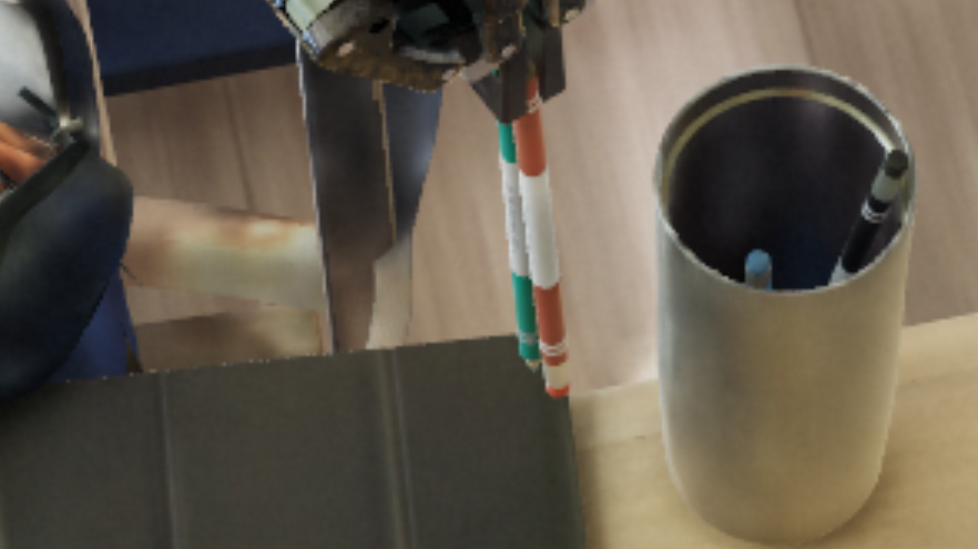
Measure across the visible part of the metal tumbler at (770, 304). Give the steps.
Real span: about 7.5 cm
Edges: (658, 304), (903, 304)
Span in pixels = 903 - 658 = 245 px
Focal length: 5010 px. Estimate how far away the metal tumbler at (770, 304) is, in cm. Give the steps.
Distance from the camera = focal length * real span / span in pixels = 5010 * 7.5 / 245 = 153.4 cm
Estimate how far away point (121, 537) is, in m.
1.644
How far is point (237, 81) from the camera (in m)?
2.631
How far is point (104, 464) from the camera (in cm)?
165.7
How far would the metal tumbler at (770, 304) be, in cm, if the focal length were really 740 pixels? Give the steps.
Distance from the camera = focal length * real span / span in pixels = 740 * 7.5 / 245 = 22.7 cm
